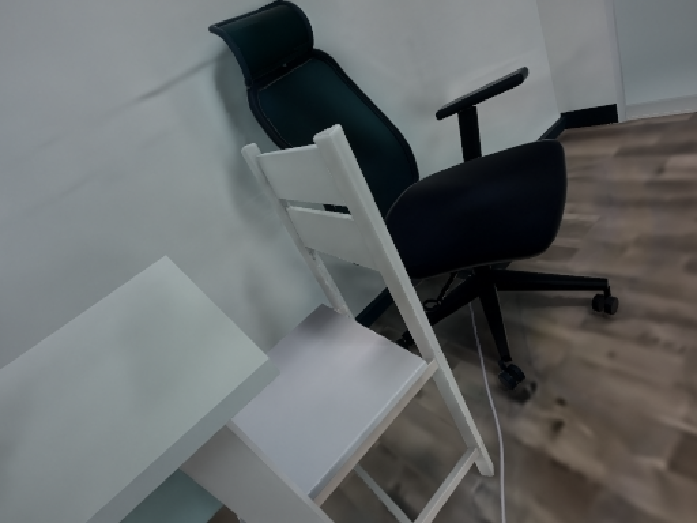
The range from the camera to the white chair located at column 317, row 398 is 0.71 m.
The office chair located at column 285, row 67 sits 1.15 m from the camera.
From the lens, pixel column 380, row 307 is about 1.56 m away.
